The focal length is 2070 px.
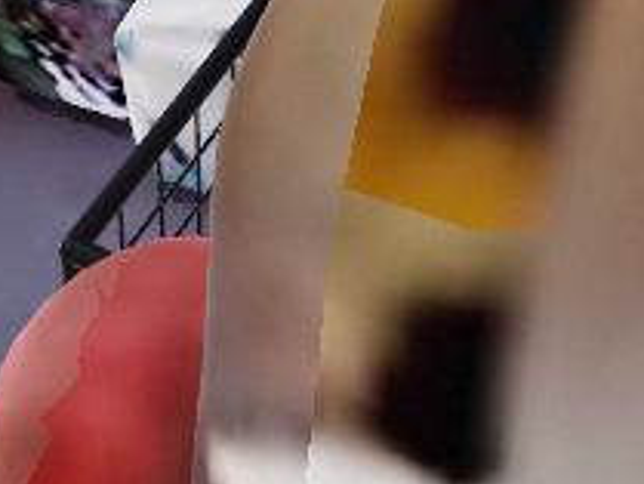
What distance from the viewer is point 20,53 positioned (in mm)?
463

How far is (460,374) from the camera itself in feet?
0.580

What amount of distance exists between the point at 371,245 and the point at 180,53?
0.820 feet

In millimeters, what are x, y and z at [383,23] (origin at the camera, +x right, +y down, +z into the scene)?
(5, -19, 177)

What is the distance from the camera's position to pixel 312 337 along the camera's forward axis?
182mm

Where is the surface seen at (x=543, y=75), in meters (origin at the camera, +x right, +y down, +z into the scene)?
(0.018, -0.014, 0.173)

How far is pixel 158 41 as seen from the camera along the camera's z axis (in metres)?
0.420

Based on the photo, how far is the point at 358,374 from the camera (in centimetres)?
18.2

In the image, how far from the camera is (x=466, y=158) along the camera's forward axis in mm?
172

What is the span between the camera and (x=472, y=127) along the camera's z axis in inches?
6.78

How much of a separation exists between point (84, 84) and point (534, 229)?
0.300 metres

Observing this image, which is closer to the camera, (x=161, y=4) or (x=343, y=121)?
(x=343, y=121)

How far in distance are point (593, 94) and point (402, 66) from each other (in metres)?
0.016

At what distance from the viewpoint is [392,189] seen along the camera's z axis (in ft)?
0.569

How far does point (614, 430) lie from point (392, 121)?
3.4cm

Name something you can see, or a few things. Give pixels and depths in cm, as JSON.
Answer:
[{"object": "brown rounded ornament", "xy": [500, 75], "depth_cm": 17.2}]
